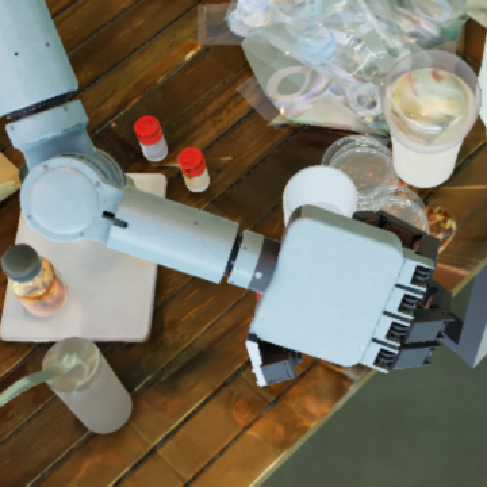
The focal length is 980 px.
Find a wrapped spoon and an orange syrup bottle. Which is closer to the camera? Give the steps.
Wrapped spoon: at (349, 96), depth: about 105.0 cm
Orange syrup bottle: at (49, 286), depth: about 90.4 cm
Depths: 90.4 < 105.0
Answer: orange syrup bottle
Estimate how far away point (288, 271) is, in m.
0.730
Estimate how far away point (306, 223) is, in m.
0.716
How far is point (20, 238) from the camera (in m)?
0.983
